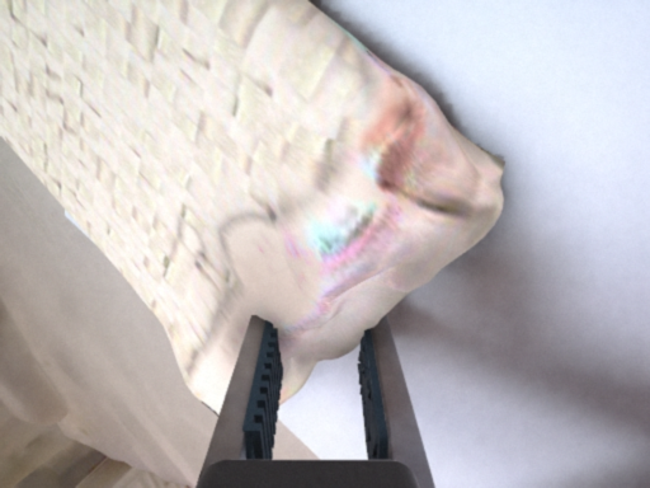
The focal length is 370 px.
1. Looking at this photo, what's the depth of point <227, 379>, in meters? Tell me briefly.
Depth: 0.141 metres.
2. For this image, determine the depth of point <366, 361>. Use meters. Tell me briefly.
Estimated at 0.104 metres.
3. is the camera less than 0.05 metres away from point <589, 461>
no
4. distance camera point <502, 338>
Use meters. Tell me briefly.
Around 0.118 metres.
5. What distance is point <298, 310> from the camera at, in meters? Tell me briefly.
Around 0.105 metres.
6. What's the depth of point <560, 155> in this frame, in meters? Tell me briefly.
About 0.090 metres.
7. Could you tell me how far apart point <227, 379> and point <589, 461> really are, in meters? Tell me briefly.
About 0.124 metres, straight-line.
